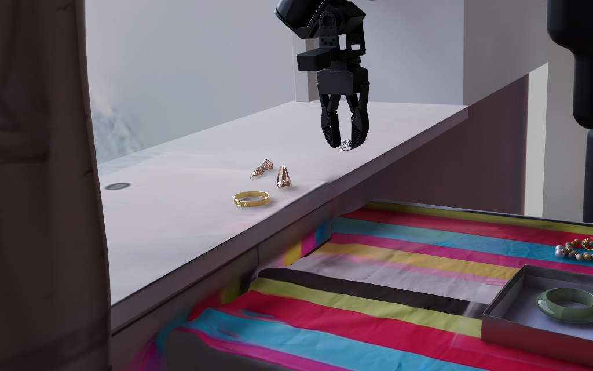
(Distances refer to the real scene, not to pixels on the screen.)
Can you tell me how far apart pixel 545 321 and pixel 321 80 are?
2.057 feet

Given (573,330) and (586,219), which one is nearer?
(573,330)

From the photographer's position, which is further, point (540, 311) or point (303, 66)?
point (303, 66)

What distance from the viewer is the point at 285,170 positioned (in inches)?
49.30

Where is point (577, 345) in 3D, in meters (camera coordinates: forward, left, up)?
(0.784, -0.315, -0.179)

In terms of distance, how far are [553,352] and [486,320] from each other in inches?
3.21

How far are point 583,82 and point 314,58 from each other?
0.509 meters

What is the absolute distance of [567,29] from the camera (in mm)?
1251

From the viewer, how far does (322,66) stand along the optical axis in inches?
47.50

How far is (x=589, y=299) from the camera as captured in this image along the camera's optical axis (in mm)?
908

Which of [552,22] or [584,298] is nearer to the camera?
[584,298]

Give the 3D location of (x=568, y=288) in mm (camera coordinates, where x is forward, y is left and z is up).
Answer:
(925, -359, -137)

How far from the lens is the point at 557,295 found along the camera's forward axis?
928 millimetres

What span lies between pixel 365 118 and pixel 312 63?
17.3cm

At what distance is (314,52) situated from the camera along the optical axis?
122.3cm

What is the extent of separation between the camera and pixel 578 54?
128.3cm

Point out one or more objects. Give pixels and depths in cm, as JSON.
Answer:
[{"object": "thin bangle", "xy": [237, 195], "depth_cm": 121.9}, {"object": "multicolour bead bracelet", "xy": [580, 257], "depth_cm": 105.6}, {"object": "green jade bangle", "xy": [581, 296], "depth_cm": 91.8}]

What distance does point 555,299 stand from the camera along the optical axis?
3.044 ft
